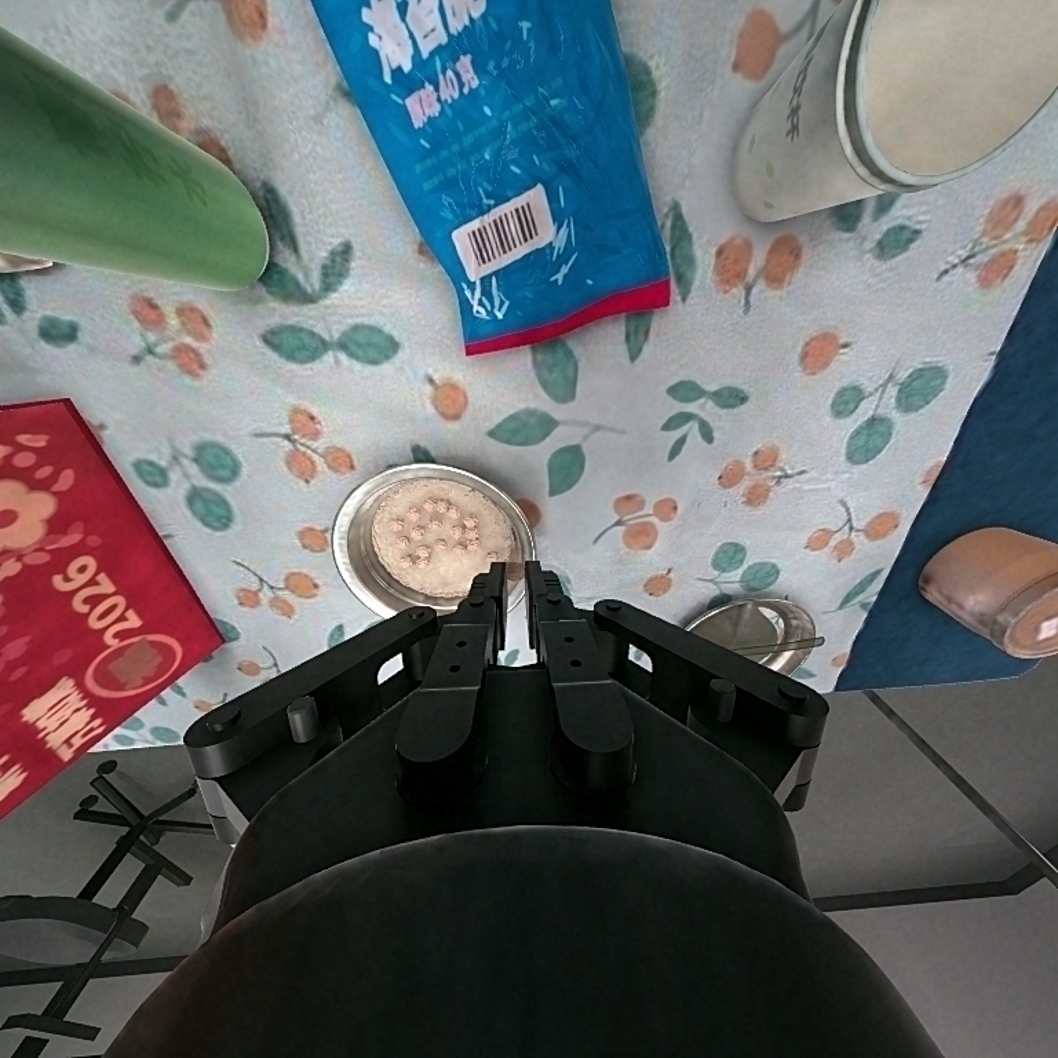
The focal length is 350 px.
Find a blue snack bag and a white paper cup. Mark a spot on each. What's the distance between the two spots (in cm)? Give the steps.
Blue snack bag: pixel (561, 201), depth ≈ 16.1 cm
White paper cup: pixel (805, 123), depth ≈ 12.8 cm
Gap in the image plane ≈ 8.7 cm
Depth gap = 16.1 − 12.8 = 3.3 cm
Straight-line distance = √(gap in the image plane² + depth gap²) = √(8.7² + 3.3²) = 9.3 cm
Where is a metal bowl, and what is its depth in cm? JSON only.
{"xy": [390, 594], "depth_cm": 26.2}
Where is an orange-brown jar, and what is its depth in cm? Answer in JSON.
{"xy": [981, 587], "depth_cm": 26.7}
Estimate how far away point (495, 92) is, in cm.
14.2
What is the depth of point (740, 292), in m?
0.203
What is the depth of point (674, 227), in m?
0.188
